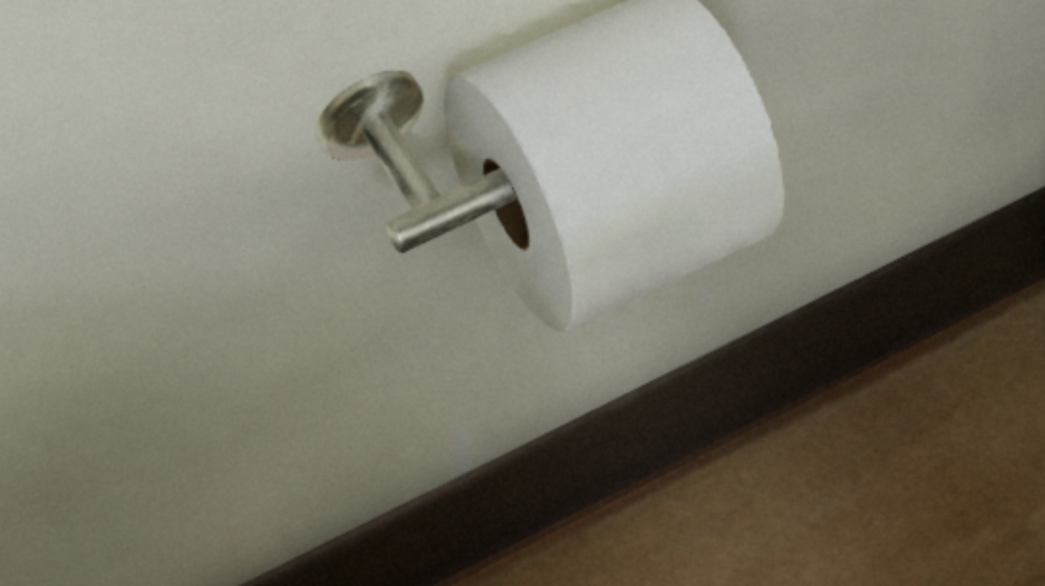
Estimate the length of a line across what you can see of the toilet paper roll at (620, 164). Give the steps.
True size ≈ 11.6 cm
Endpoints: (561, 29), (671, 281)
Size in the image = √((671 - 561)² + (281 - 29)²) = 275 px
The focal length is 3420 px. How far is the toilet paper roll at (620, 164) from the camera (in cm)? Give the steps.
Distance from the camera = focal length · true size / size in the image = 3420 · 11.6 / 275 = 144.3 cm
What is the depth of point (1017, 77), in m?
1.78
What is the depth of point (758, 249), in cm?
177.9
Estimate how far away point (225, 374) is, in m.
1.59
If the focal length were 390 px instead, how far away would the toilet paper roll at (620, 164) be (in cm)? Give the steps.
Distance from the camera = focal length · true size / size in the image = 390 · 11.6 / 275 = 16.5 cm
